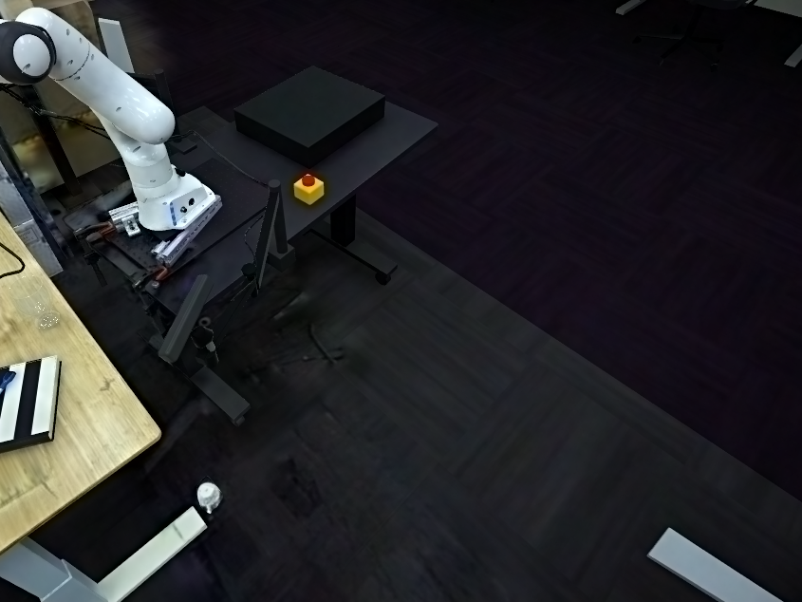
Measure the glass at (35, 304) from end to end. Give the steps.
True size: about 14.7 cm
Edge pixels: (22, 277), (47, 328)
Apparent size = sqrt((47 - 22)^2 + (328 - 277)^2) = 57 px
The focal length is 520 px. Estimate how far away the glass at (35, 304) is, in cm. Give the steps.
Depth = focal length * true size / apparent size = 520 * 14.7 / 57 = 134.1 cm
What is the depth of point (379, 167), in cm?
174.5
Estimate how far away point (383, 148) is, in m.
1.818
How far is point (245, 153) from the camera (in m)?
1.801
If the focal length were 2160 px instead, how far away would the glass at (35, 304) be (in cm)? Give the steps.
Depth = focal length * true size / apparent size = 2160 * 14.7 / 57 = 557.1 cm
